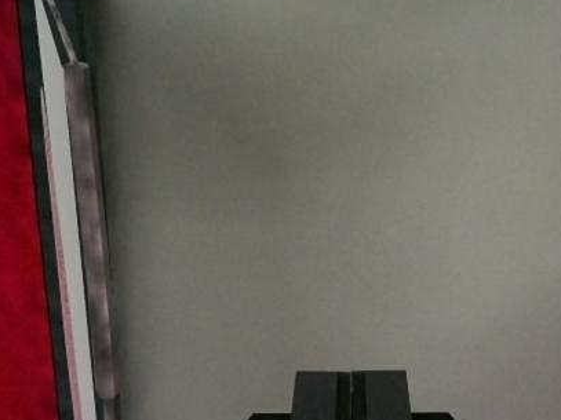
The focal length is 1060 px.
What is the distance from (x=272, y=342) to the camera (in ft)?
0.75

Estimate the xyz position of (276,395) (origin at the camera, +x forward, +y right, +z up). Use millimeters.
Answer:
(236, -1, -41)

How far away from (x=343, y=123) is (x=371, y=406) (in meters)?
0.09

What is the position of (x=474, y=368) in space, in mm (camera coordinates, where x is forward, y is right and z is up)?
(230, 42, -34)

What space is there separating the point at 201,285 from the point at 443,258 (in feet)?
0.17

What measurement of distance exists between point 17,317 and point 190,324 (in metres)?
0.04

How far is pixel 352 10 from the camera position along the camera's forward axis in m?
0.20

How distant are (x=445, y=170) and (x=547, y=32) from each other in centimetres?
3.4

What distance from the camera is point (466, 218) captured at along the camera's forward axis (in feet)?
0.70

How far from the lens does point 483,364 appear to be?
9.02 inches

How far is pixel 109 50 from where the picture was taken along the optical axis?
205 mm

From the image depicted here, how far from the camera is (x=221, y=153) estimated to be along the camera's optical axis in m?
0.21

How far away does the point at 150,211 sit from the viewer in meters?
0.22

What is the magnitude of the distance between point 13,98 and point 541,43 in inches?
3.92

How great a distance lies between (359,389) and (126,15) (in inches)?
4.06

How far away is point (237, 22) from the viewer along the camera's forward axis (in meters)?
0.20

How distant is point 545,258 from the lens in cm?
21.8

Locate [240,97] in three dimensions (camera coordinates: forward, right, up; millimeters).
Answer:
(207, -8, 22)
